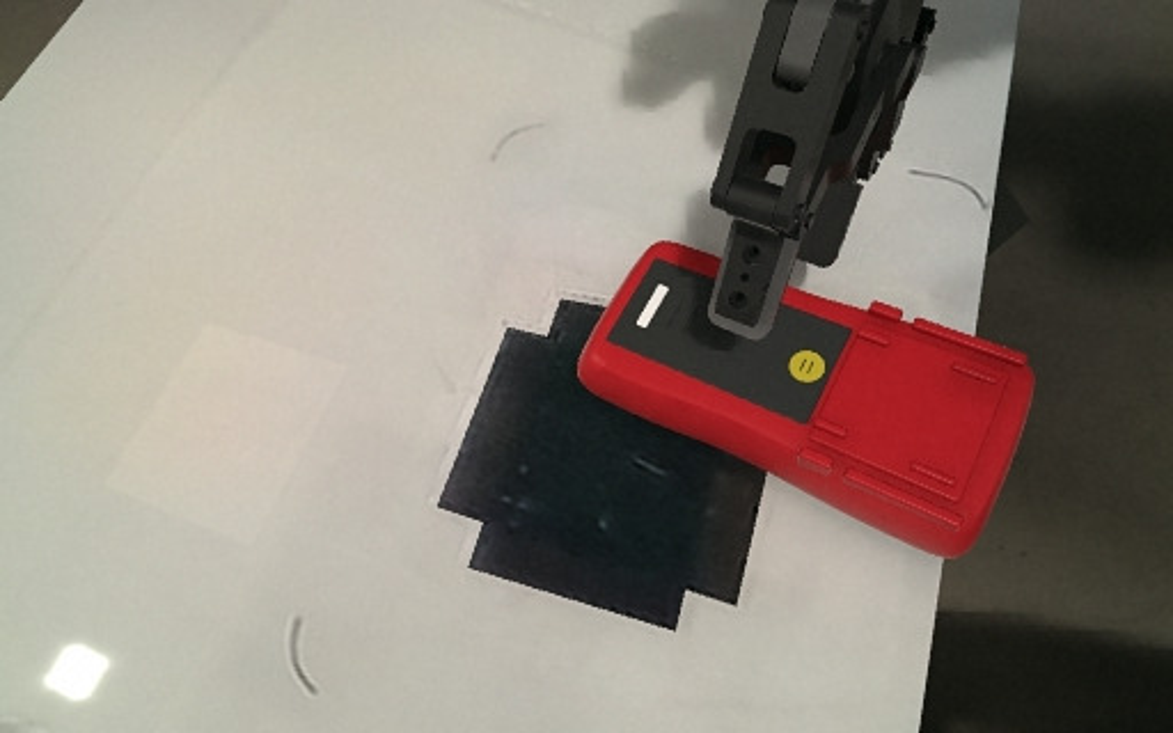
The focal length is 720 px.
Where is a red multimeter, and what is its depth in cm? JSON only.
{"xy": [837, 390], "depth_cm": 30.7}
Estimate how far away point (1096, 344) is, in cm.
108.5
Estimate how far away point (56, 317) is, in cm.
48.4
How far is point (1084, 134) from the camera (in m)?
1.246
